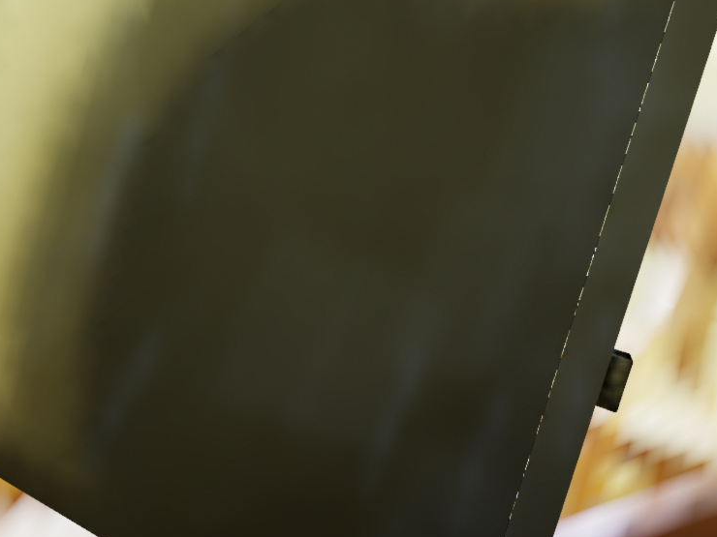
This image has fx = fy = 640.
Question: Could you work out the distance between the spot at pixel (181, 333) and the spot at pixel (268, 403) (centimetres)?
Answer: 40

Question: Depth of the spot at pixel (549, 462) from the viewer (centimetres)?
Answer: 174

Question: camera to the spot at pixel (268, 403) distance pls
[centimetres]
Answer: 204

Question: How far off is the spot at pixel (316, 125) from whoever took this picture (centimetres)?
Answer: 201

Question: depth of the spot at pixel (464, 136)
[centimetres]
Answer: 184

